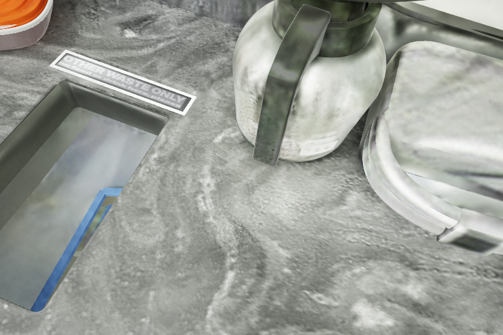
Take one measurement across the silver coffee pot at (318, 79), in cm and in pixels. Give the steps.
Real size ≈ 14.6 cm
Opposite edges: (233, 85), (385, 75)
Size in the image = sqrt((385 - 233)^2 + (85 - 75)^2) = 152 px
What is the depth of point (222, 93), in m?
0.46
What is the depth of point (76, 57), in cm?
46.5
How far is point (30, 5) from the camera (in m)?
0.43
